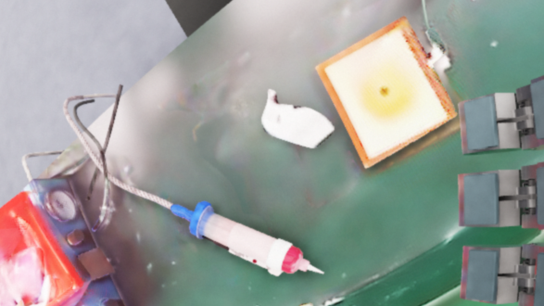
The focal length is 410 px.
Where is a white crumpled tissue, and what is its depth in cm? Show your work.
Location: (289, 120)
Edge pixels: (265, 109), (327, 139)
Size in pixels = sqrt((327 - 265)^2 + (139 - 109)^2) = 69 px
Actual size ≈ 6.8 cm
Depth = focal length * actual size / size in pixels = 410 * 6.8 / 69 = 40.4 cm
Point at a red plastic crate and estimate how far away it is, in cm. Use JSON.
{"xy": [5, 229], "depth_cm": 43.4}
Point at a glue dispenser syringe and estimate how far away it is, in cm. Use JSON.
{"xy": [215, 226], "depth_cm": 40.2}
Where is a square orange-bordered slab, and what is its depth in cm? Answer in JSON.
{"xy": [389, 89], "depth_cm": 34.3}
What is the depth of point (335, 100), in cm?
36.7
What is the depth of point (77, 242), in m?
0.46
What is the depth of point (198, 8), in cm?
89.3
